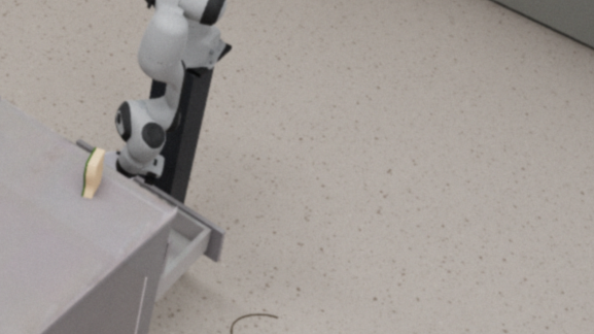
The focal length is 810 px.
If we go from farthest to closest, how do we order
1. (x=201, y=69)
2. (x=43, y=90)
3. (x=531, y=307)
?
1. (x=43, y=90)
2. (x=531, y=307)
3. (x=201, y=69)

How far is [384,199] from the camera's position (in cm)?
361.7

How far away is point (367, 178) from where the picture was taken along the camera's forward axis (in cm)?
368.9

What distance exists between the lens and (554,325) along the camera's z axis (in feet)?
10.88

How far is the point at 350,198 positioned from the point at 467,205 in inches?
22.21

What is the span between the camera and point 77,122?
137.05 inches

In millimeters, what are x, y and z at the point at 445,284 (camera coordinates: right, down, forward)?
(602, 477, 3330)

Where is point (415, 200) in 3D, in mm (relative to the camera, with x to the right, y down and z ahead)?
(527, 151, 3664)

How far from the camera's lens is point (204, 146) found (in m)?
3.57

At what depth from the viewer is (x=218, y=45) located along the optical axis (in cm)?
260.7

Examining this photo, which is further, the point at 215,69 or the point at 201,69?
the point at 215,69

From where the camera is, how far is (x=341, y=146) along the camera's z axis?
3.81 meters

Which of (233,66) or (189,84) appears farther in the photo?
(233,66)

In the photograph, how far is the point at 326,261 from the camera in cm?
325.4

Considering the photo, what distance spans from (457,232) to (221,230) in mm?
1391

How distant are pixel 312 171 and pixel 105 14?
1.40 m

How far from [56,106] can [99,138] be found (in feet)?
0.88
